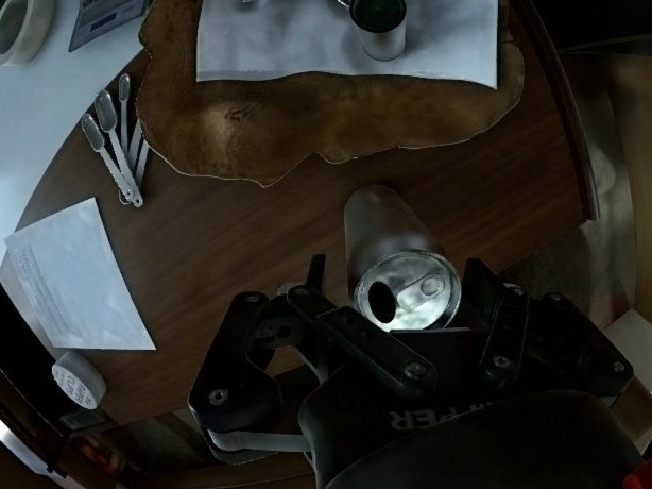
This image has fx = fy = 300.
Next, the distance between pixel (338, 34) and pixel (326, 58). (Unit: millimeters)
24 mm
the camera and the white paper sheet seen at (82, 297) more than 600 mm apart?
no
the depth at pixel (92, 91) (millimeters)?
238 mm
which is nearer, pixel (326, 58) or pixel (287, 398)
pixel (326, 58)
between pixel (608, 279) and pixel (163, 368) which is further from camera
pixel (608, 279)
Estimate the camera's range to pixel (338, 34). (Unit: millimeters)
205 mm
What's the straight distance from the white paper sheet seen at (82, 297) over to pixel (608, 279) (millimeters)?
1381 mm
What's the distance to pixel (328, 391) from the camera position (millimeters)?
71 mm
